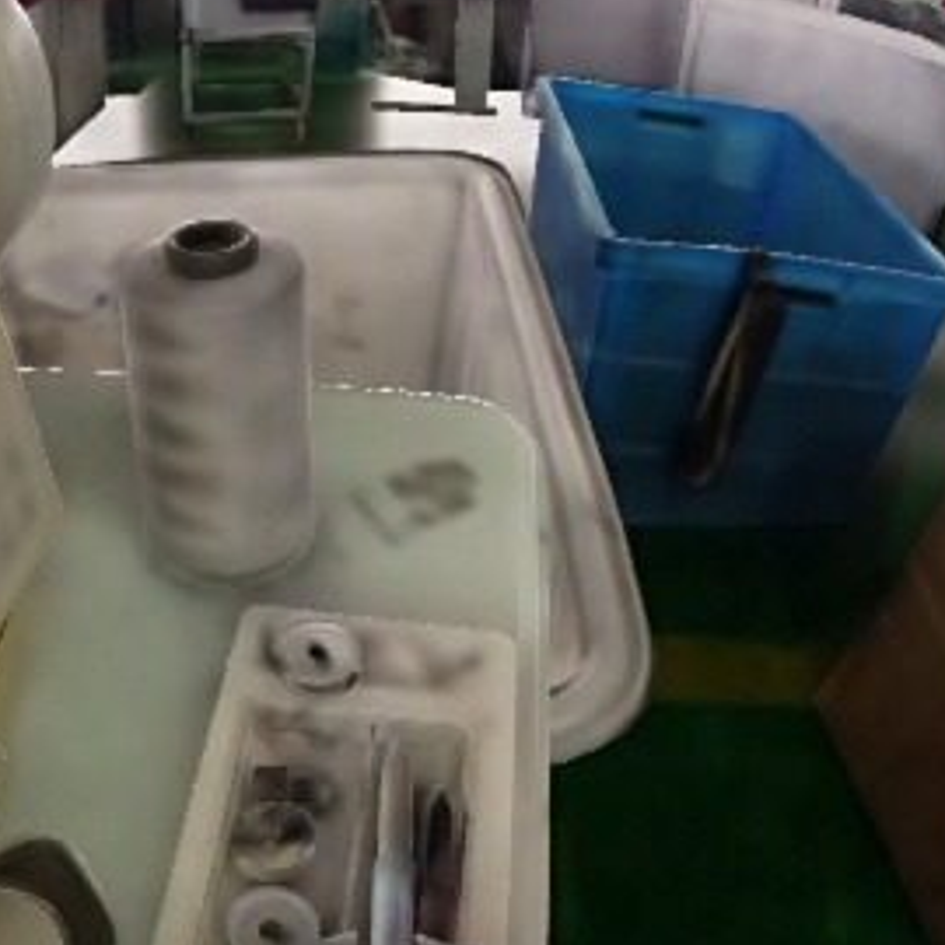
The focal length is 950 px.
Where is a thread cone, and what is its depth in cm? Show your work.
Pixel: (236, 502)
Edges: (129, 406), (310, 399)
Size in the image = sqrt((310 - 129)**2 + (406 - 399)**2) = 181 px
Real size ~ 5.6 cm
Distance from the camera = focal length * real size / size in the image = 950 * 5.6 / 181 = 29.4 cm
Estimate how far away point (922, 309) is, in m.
1.164
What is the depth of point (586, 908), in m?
1.016
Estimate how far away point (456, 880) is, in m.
0.253
